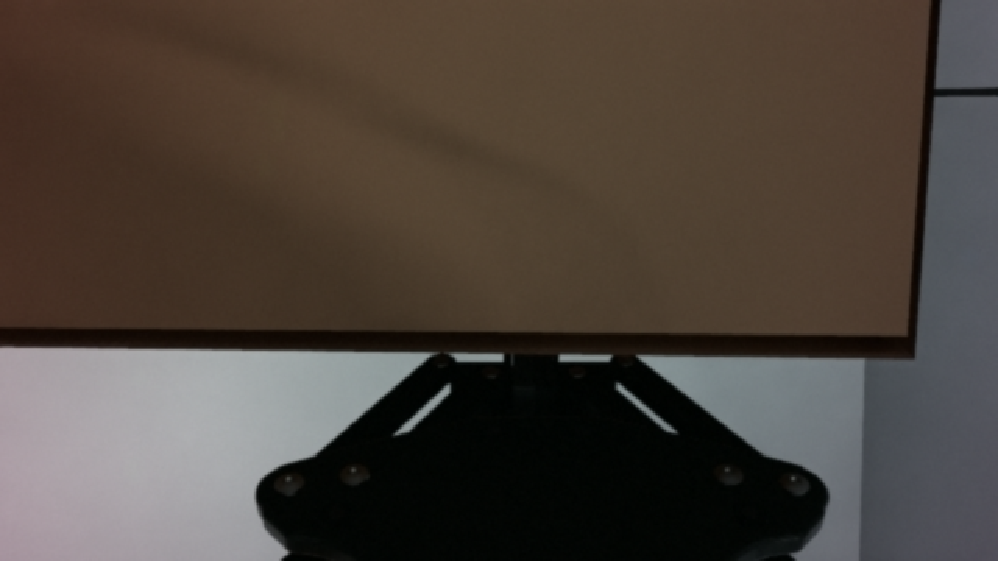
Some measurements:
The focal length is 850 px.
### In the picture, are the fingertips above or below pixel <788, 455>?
The fingertips appear above pixel <788, 455> in the picture.

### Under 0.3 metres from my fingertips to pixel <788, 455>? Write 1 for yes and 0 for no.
0

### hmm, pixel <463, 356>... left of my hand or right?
Left, no doubt.

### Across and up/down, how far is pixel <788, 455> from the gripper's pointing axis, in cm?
Go 17.8 centimetres right and 26.2 centimetres down.

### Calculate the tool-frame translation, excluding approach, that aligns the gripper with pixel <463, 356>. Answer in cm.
Move 2.4 centimetres left and 13.9 centimetres down.

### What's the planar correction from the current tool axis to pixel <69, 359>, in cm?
It's 18.1 centimetres left and 9.3 centimetres down.

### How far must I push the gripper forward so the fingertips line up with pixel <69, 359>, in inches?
Approximately 4.4 inches.

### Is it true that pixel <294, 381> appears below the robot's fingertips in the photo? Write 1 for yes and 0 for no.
1.

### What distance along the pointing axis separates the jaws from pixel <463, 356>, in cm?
Estimated 17.9 centimetres.

